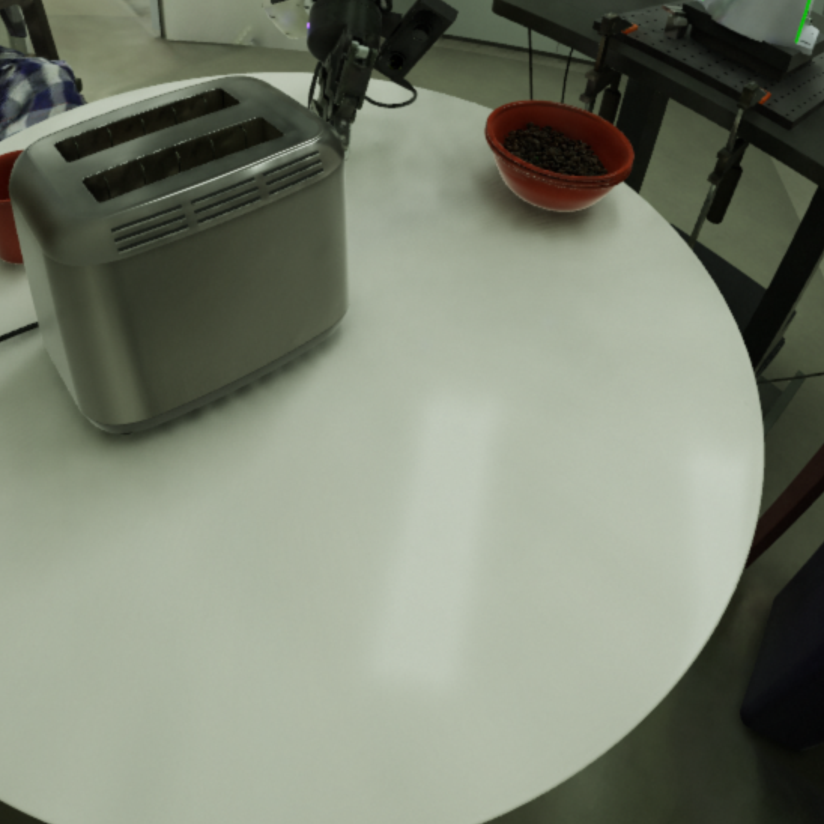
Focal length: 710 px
The real-world width of the silver toaster located at column 175, row 250 is close to twenty-three centimetres.
Judging by eye, the silver toaster located at column 175, row 250 is forty-two centimetres from the camera.
